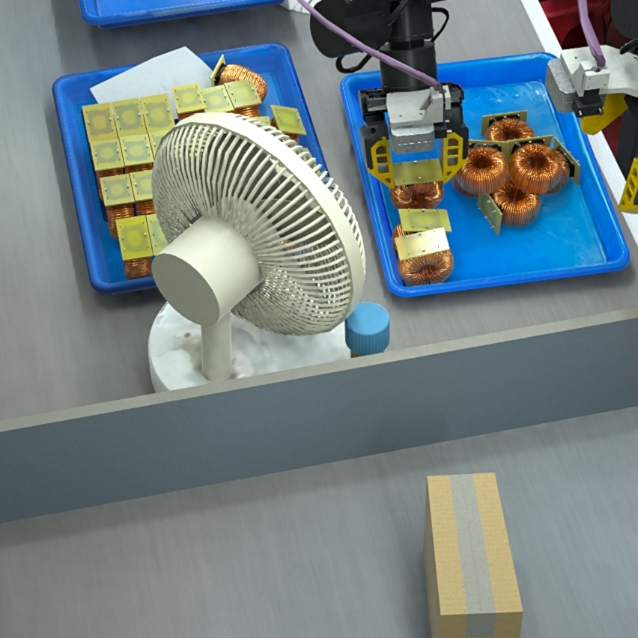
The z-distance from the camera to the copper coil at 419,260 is 6.1 feet.
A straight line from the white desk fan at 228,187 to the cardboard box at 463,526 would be 1.2 feet long.
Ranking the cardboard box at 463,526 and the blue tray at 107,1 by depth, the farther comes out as the blue tray.
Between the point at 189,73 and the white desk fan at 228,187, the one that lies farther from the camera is the point at 189,73.
